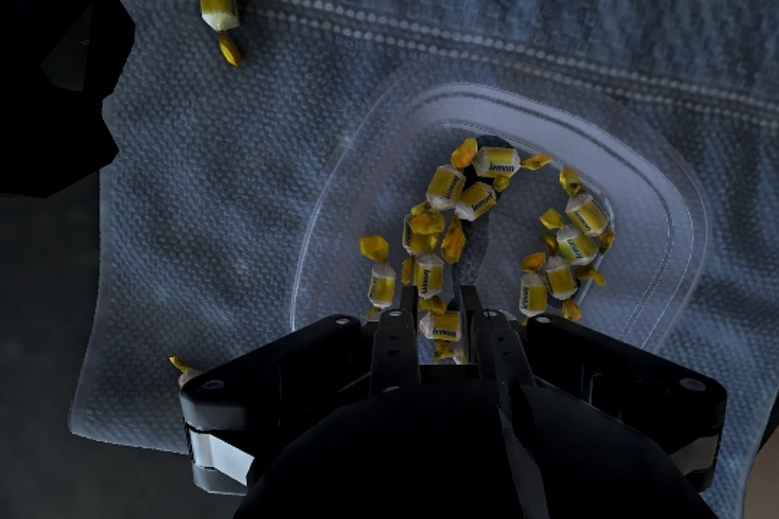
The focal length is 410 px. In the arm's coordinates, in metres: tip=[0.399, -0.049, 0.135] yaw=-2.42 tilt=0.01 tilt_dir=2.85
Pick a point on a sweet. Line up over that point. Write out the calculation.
Sweet: pixel (430, 280)
Spot straight below the gripper: (435, 283)
Gap right in the picture ≈ -0.003 m
Gap up in the picture ≈ 0.001 m
Picture right, in the arm's axes = (cos(yaw), sin(yaw)) = (cos(-2.42), sin(-2.42)) = (-0.751, -0.661)
Picture up, in the arm's axes = (-sin(yaw), cos(yaw)) = (0.661, -0.751)
Move = gap right × picture right + gap up × picture up = -0.003 × (-0.751, -0.661) + 0.001 × (0.661, -0.751) = (0.003, 0.001) m
Target = tip + move = (0.399, -0.049) + (0.003, 0.001) = (0.402, -0.048) m
Distance to move = √(0.003² + 0.001²) = 0.003 m
Lined up before moving (within 0.02 m)? 0.003 < 0.02, so yes
